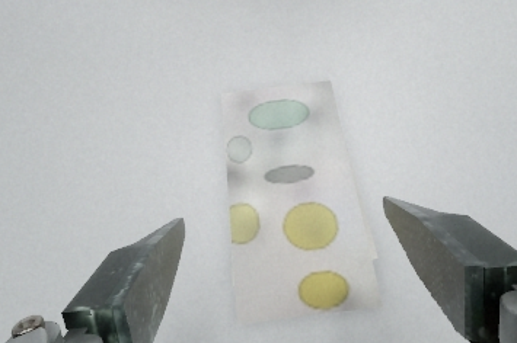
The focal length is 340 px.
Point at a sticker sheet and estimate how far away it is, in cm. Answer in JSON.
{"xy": [274, 160], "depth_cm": 20.0}
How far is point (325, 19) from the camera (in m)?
0.252
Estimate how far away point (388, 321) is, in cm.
17.1
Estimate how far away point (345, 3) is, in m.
0.257
